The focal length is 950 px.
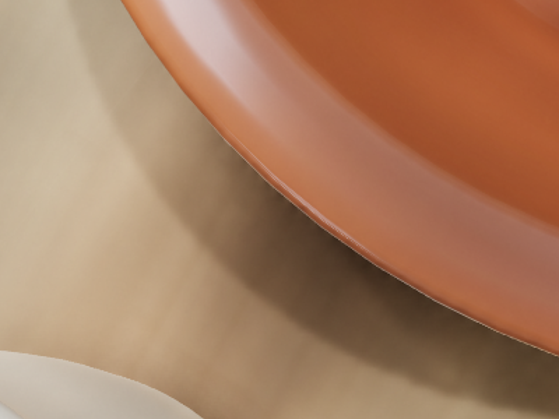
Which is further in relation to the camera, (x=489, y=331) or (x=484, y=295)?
(x=489, y=331)

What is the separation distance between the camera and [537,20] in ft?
0.415

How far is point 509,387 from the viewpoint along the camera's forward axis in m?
0.131

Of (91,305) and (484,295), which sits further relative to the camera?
(91,305)

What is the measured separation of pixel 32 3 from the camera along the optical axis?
5.89 inches

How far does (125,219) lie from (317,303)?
3.2 cm

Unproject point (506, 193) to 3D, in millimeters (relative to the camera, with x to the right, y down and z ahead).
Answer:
(21, -2, 89)

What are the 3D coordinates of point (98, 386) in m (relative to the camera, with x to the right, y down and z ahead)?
(-0.020, 0.019, 0.106)

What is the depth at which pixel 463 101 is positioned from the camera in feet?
0.328

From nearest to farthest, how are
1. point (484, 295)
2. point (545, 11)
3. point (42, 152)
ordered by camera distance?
1. point (484, 295)
2. point (545, 11)
3. point (42, 152)

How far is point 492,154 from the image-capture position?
0.094 m

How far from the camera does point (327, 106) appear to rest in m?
0.090

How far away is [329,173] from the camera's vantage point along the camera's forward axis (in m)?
0.090

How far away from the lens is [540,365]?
13.0 cm

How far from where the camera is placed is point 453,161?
0.090m

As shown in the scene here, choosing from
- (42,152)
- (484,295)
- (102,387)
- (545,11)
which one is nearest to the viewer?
(484,295)

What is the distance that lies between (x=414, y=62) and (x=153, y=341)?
0.063 metres

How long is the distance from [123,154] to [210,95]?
0.055 metres

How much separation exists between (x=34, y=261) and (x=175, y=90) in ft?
0.112

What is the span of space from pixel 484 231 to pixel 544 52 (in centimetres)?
4.3

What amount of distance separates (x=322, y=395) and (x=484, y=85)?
0.054 m

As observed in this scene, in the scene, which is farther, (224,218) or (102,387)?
(224,218)

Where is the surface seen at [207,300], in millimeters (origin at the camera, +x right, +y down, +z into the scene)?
(-11, 13, 141)
